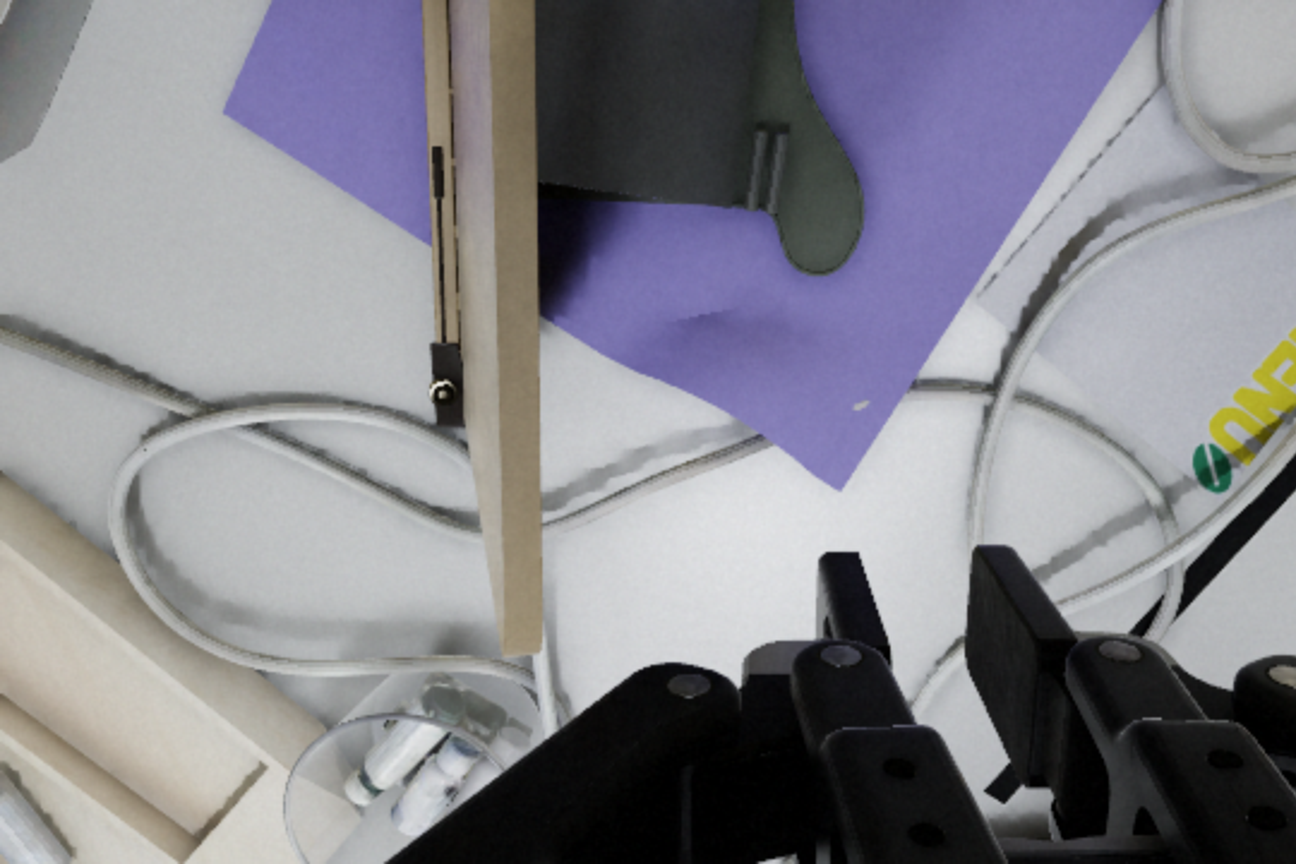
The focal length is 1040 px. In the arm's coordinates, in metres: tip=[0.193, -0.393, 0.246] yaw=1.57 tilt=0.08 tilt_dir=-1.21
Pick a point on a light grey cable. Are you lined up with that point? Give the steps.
Light grey cable: pixel (1186, 116)
Where the gripper would land: (844, 290)
Offset right in the picture ≈ 0.138 m
Offset up in the picture ≈ 0.079 m
Picture right, in the arm's axes = (cos(yaw), sin(yaw)) = (cos(1.57), sin(1.57)) = (0.001, 1.000)
Picture up, in the arm's axes = (-sin(yaw), cos(yaw)) = (-1.000, 0.001)
Move = offset right × picture right + offset up × picture up = 0.138 × (0.001, 1.000) + 0.079 × (-1.000, 0.001) = (-0.079, 0.138) m
New position = tip + move = (0.193, -0.393) + (-0.079, 0.138) = (0.114, -0.255) m
Distance to move = √((-0.079)² + 0.138²) = 0.159 m
Lined up (within 0.02 m)? 0.159 ≥ 0.02, so no
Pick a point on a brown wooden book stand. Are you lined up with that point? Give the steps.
Brown wooden book stand: pixel (490, 102)
Where the gripper would land: (844, 290)
Offset right in the picture ≈ -0.087 m
Offset up in the picture ≈ 0.078 m
Picture right, in the arm's axes = (cos(yaw), sin(yaw)) = (cos(1.57), sin(1.57)) = (0.001, 1.000)
Picture up, in the arm's axes = (-sin(yaw), cos(yaw)) = (-1.000, 0.001)
Move = offset right × picture right + offset up × picture up = -0.087 × (0.001, 1.000) + 0.078 × (-1.000, 0.001) = (-0.078, -0.087) m
New position = tip + move = (0.193, -0.393) + (-0.078, -0.087) = (0.115, -0.480) m
Distance to move = √((-0.078)² + (-0.087)²) = 0.117 m
Lined up (within 0.02 m)? 0.117 ≥ 0.02, so no
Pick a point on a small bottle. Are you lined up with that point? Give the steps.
Small bottle: pixel (433, 781)
Where the gripper would land: (844, 290)
Offset right in the picture ≈ -0.193 m
Offset up in the picture ≈ -0.242 m
Picture right, in the arm's axes = (cos(yaw), sin(yaw)) = (cos(1.57), sin(1.57)) = (0.001, 1.000)
Picture up, in the arm's axes = (-sin(yaw), cos(yaw)) = (-1.000, 0.001)
Move = offset right × picture right + offset up × picture up = -0.193 × (0.001, 1.000) + (-0.242) × (-1.000, 0.001) = (0.242, -0.193) m
New position = tip + move = (0.193, -0.393) + (0.242, -0.193) = (0.435, -0.586) m
Distance to move = √(0.242² + (-0.193)²) = 0.310 m
Lined up (within 0.02 m)? 0.310 ≥ 0.02, so no
